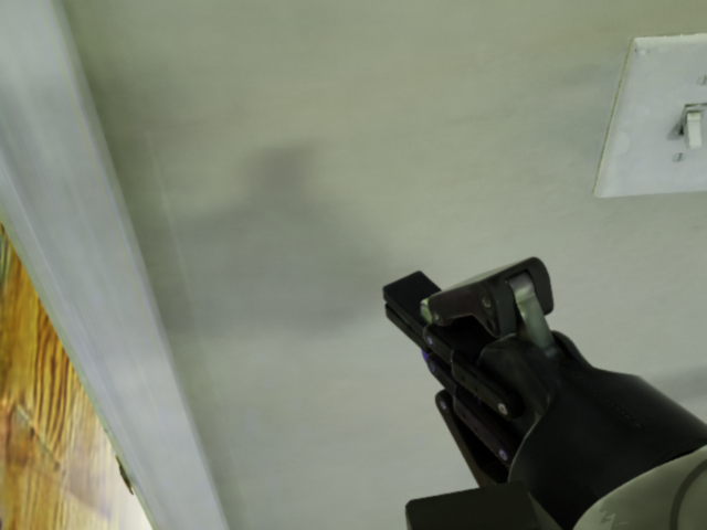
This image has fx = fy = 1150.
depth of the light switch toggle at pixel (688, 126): 58.0 cm.
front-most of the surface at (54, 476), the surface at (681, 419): The surface at (681, 419).
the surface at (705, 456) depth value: 25.4 cm.
